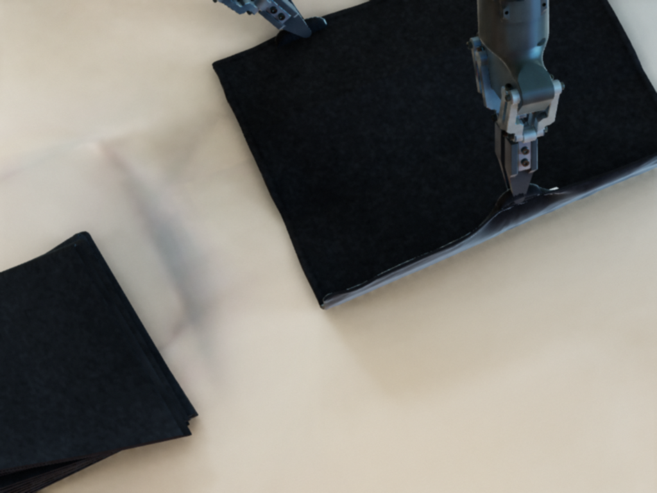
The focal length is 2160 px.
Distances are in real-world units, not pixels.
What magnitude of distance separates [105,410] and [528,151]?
14.31 inches

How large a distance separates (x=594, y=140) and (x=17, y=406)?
0.490m

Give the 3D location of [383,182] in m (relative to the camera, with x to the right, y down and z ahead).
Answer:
(0.043, -0.050, 1.692)

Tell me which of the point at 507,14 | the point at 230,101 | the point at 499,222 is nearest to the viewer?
the point at 507,14

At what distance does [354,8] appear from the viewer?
1.757 metres

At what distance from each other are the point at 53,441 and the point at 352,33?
0.419 metres

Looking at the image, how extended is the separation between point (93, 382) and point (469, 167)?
338 mm

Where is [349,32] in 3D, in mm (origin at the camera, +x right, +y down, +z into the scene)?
(17, -172, 1743)

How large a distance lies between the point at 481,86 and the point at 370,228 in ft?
0.597

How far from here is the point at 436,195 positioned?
5.521 ft

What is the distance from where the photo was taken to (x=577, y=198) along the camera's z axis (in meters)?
1.646

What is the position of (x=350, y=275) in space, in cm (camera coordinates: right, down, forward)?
(1.7, 2.2, 166.3)

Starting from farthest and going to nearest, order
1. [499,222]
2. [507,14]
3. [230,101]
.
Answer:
[230,101], [499,222], [507,14]

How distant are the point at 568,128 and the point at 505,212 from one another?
0.420 ft

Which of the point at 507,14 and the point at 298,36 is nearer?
the point at 507,14

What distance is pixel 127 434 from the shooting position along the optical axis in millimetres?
1584

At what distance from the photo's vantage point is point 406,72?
5.627ft

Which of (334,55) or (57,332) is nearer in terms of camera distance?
(57,332)

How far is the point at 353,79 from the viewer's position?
1718 millimetres

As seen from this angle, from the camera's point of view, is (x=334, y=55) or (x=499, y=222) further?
(x=334, y=55)

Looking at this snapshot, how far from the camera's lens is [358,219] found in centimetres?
168.1

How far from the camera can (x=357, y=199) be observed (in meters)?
1.688

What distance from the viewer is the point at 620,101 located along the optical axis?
1.701 m
